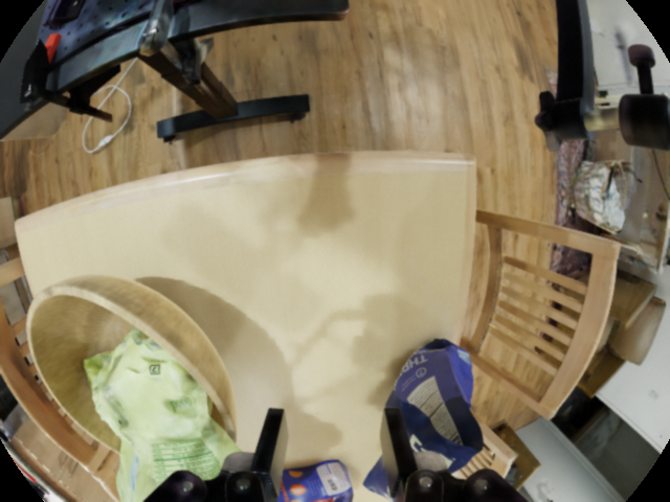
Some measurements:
The distance from the camera to the chair seen at (x=555, y=395) is 42.0cm.
The distance from pixel (x=154, y=474) to the chair seen at (x=555, y=395) is 77.8cm.
In camera coordinates, pixel (x=254, y=41) has a depth of 82.1cm.
